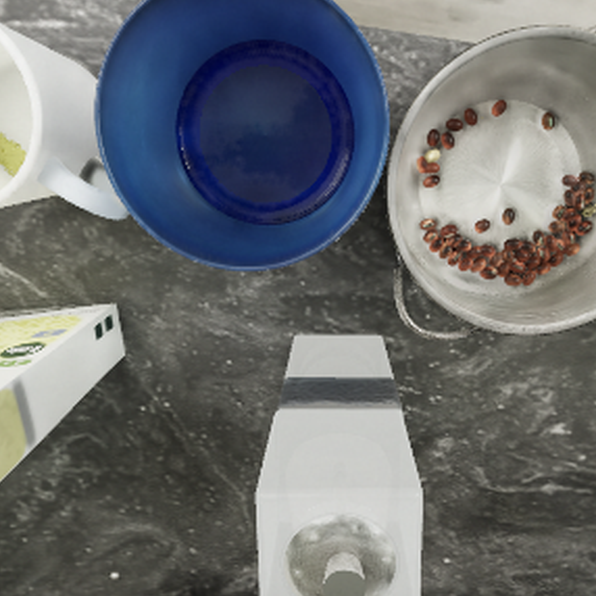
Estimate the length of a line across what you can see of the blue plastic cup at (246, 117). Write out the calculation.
Actual size ≈ 8.5 cm
Endpoints: (93, 117), (389, 117)
Size in the image = 389 - 93 = 296 px
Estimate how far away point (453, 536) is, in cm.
33.4
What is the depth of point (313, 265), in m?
0.298
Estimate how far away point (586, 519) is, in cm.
33.2
